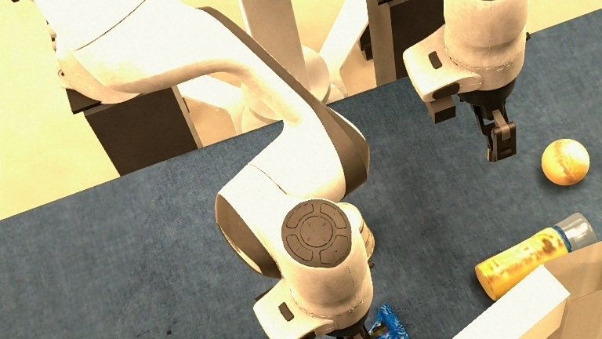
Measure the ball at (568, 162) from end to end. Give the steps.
Real size ≈ 6.3 cm
Edges: (541, 162), (589, 162)
Size in the image = 589 - 541 = 48 px
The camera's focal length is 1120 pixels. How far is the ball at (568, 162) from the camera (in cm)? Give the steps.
Depth = focal length · real size / size in the image = 1120 · 6.3 / 48 = 147.0 cm
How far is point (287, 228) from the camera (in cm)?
109.7
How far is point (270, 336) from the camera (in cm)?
121.8
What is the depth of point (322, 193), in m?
1.17
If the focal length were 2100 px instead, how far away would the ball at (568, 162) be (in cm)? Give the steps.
Depth = focal length · real size / size in the image = 2100 · 6.3 / 48 = 275.6 cm
